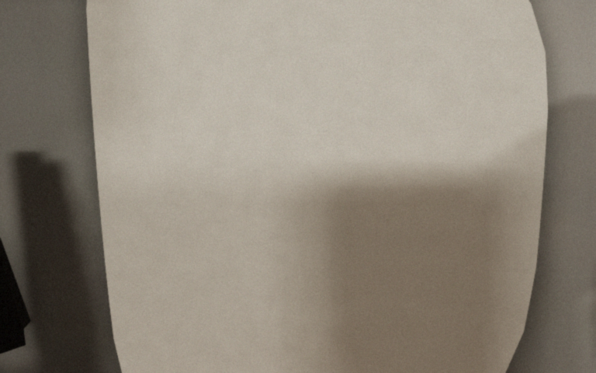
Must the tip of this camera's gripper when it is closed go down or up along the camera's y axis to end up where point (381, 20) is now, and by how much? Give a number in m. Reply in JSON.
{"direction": "up", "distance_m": 0.024}

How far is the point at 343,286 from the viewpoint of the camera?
77mm

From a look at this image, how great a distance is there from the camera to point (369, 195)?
0.074 meters

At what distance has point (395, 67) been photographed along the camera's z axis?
7.1 centimetres

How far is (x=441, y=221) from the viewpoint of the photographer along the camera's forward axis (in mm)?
74

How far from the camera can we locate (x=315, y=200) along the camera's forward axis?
0.074 m

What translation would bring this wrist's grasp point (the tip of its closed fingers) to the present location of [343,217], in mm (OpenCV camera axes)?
(2, -1, 10)

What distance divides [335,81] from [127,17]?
1.02 inches

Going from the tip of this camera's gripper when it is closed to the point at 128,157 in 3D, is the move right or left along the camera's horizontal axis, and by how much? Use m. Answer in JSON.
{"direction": "left", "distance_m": 0.024}

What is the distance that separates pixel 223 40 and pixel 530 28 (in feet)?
0.119

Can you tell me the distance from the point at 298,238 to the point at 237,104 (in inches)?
0.72

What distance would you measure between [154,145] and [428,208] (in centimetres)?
3.5

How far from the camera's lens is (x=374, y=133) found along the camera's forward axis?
0.072 meters

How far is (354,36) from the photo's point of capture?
0.071 meters

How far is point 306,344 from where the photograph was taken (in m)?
0.080

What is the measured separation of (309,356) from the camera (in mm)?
80

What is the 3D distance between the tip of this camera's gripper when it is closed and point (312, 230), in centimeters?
1.1

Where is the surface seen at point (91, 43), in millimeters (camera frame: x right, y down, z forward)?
(-25, -17, 71)

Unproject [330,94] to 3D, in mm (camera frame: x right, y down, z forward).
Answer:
(4, -11, 72)

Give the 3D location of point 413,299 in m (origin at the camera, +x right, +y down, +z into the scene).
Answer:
(0.015, 0.015, 0.077)

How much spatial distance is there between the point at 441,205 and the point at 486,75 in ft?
0.054
